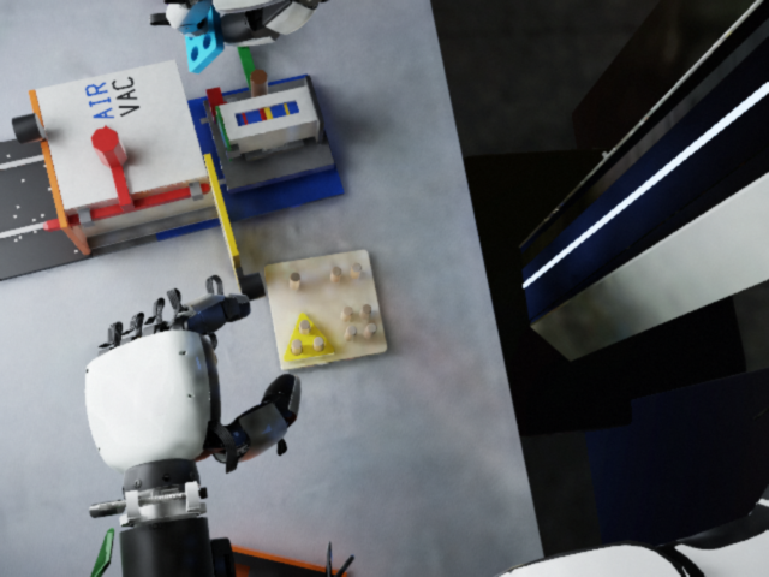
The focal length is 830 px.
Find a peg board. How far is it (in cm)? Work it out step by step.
Position in the image: (358, 325)
Edge pixels: (316, 257), (334, 362)
Span in pixels = √((334 − 316)² + (362 − 257)²) = 107 px
Physical span ≈ 10.9 cm
Distance from the camera = focal length × physical span / span in pixels = 830 × 10.9 / 107 = 84.6 cm
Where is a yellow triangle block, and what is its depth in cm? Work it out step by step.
Position in the image: (308, 338)
Edge pixels: (290, 336), (333, 352)
Span in pixels = √((333 − 290)² + (352 − 336)²) = 46 px
Physical span ≈ 4.5 cm
Distance from the camera = focal length × physical span / span in pixels = 830 × 4.5 / 46 = 81.2 cm
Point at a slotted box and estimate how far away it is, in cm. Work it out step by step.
Position in the image: (306, 123)
Edge pixels: (218, 125), (319, 105)
Span in pixels = √((319 − 218)² + (125 − 105)²) = 103 px
Physical span ≈ 9.9 cm
Distance from the camera = focal length × physical span / span in pixels = 830 × 9.9 / 103 = 79.8 cm
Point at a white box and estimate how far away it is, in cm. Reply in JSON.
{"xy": [158, 142], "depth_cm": 75.3}
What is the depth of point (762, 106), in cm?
71.4
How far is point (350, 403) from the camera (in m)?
0.821
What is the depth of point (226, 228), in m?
0.701
